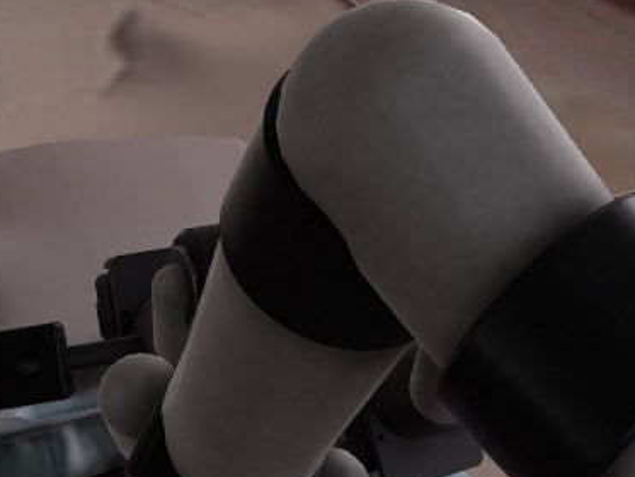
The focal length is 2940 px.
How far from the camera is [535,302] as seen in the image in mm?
911

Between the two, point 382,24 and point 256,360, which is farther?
point 256,360

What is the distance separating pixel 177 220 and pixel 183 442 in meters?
0.708

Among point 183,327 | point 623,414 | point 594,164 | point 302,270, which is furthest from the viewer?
point 594,164

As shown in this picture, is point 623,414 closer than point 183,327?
Yes

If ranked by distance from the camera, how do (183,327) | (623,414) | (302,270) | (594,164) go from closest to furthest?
(623,414), (302,270), (183,327), (594,164)

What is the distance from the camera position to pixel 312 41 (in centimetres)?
95.7

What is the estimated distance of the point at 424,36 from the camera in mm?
937

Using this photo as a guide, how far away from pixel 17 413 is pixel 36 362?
148 mm

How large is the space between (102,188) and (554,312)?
38.42 inches

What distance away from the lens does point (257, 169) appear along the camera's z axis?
971 millimetres

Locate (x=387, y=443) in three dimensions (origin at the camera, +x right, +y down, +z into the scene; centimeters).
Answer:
(3.8, 11.2, 160.8)

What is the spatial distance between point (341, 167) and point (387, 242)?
2.8cm

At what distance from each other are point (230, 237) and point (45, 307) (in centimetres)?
74.0

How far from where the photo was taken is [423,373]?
153.8 centimetres

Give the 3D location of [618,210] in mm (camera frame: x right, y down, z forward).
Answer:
(95, -9, 927)

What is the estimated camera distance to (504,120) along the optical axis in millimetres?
933

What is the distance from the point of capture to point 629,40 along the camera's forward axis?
330.3 centimetres

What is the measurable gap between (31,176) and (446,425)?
0.418 meters

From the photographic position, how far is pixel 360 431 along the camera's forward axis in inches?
63.78

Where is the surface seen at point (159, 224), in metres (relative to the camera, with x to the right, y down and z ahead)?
(-0.098, -0.009, 1.821)

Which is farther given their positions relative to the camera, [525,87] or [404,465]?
[404,465]

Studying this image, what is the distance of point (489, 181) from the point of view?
3.036 ft
